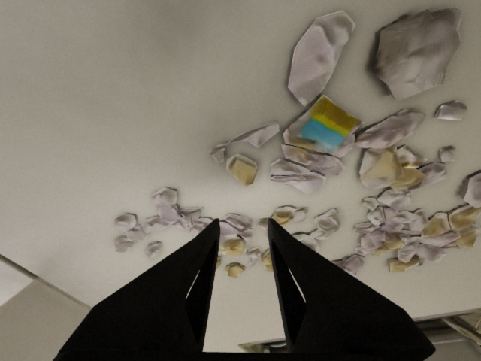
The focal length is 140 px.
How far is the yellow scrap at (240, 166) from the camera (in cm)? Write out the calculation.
Physical size: about 3.2 cm
Opposite edges: (230, 157), (254, 178)
Apparent size = sqrt((254 - 230)^2 + (178 - 157)^2) = 32 px
Depth = focal length * physical size / apparent size = 140 * 3.2 / 32 = 14.0 cm
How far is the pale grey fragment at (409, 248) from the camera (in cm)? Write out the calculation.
Physical size: about 3.5 cm
Opposite edges: (398, 259), (419, 240)
Apparent size = sqrt((419 - 398)^2 + (259 - 240)^2) = 28 px
Depth = focal length * physical size / apparent size = 140 * 3.5 / 28 = 17.5 cm
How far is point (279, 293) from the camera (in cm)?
8.2
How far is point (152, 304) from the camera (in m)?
0.04
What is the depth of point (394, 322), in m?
0.03
